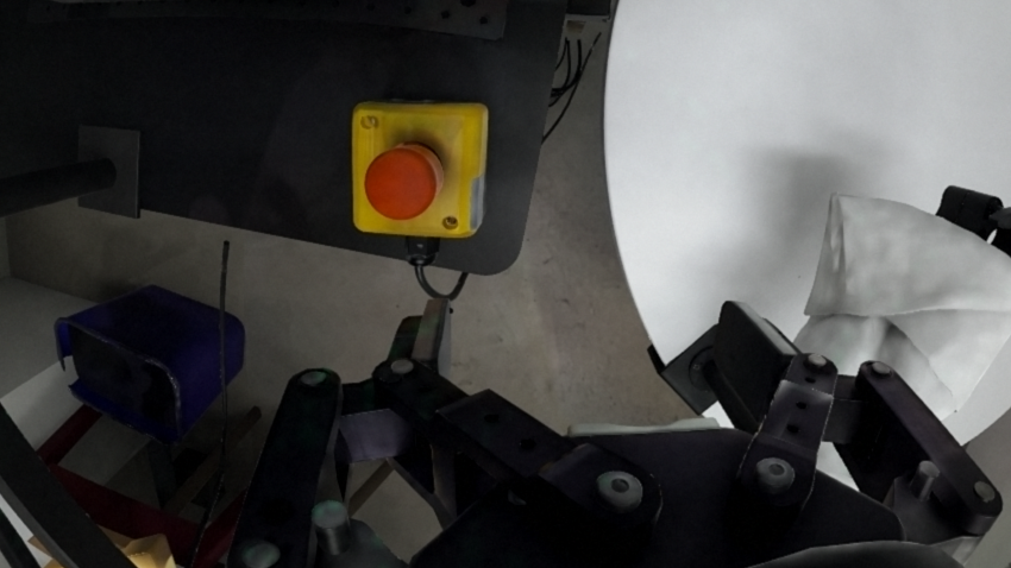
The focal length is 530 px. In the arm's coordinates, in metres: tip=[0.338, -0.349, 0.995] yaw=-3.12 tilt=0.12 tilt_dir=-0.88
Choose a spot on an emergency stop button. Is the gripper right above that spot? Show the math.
Emergency stop button: pixel (409, 169)
Where the gripper would land: (536, 149)
Gap right in the picture ≈ -0.076 m
Gap up in the picture ≈ 0.036 m (as if seen from straight overhead; perspective puts the point's pixel below the landing spot)
Picture right, in the arm's axes = (cos(yaw), sin(yaw)) = (cos(-3.12), sin(-3.12)) = (-1.000, -0.022)
Picture up, in the arm's axes = (-sin(yaw), cos(yaw)) = (0.022, -1.000)
Move = gap right · picture right + gap up · picture up = -0.076 · (-1.000, -0.022) + 0.036 · (0.022, -1.000) = (0.077, -0.034) m
Target = tip + move = (0.338, -0.349) + (0.077, -0.034) = (0.415, -0.383) m
Distance to move = √(0.077² + (-0.034)²) = 0.084 m
Lined up (within 0.02 m)? 0.084 ≥ 0.02, so no
